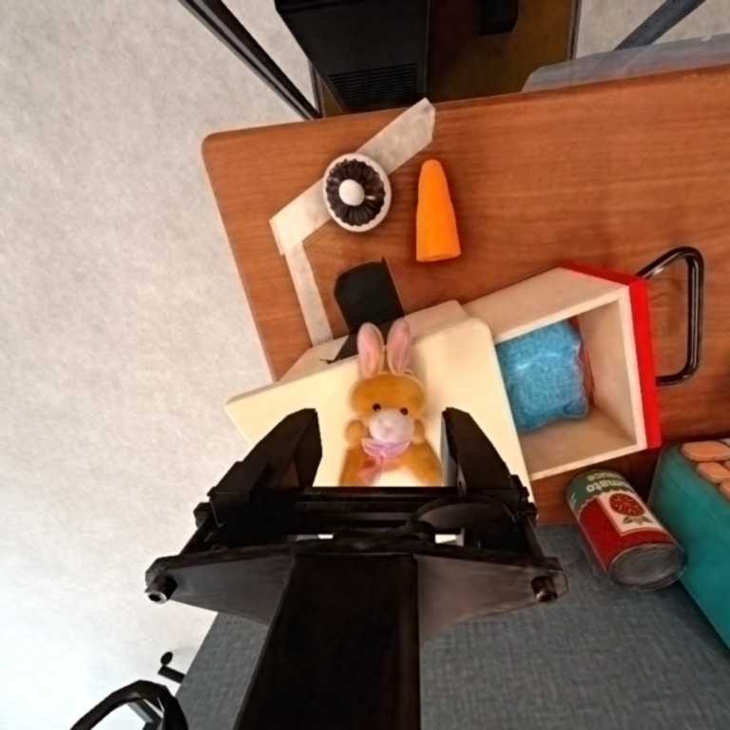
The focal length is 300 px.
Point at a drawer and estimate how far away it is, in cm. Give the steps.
Pixel: (557, 293)
Edge pixels: (577, 264), (628, 453)
Size in pixels = √((628 - 577)² + (453 - 264)²) = 196 px
Real size ≈ 12.9 cm
Depth = focal length × real size / size in pixels = 300 × 12.9 / 196 = 19.7 cm
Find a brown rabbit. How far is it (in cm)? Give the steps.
Pixel: (380, 415)
Edge pixels: (389, 331), (389, 474)
Size in pixels = 474 - 331 = 143 px
Real size ≈ 6.6 cm
Depth = focal length × real size / size in pixels = 300 × 6.6 / 143 = 13.8 cm
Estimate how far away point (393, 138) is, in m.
0.204
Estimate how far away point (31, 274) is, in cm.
89.9
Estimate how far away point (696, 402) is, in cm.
28.0
